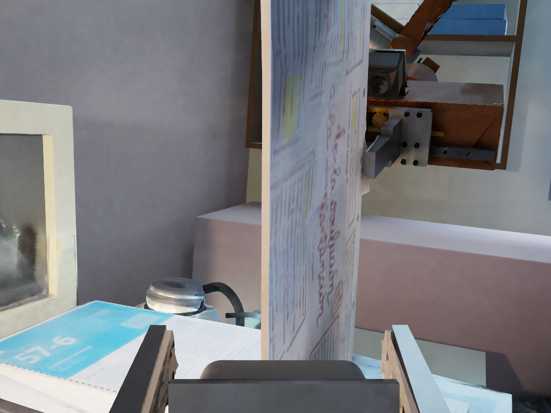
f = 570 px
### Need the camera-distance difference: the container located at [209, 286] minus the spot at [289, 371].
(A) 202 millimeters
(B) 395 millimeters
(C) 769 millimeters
(C)

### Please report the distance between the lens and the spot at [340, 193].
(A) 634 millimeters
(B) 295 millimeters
(B)

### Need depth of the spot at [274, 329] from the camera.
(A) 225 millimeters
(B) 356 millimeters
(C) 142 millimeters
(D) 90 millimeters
(A)

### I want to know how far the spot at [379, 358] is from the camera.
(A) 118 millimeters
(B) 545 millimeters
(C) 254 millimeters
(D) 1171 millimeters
(D)

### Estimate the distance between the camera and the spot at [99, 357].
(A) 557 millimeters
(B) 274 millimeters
(A)

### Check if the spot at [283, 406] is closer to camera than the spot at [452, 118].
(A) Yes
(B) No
(A)

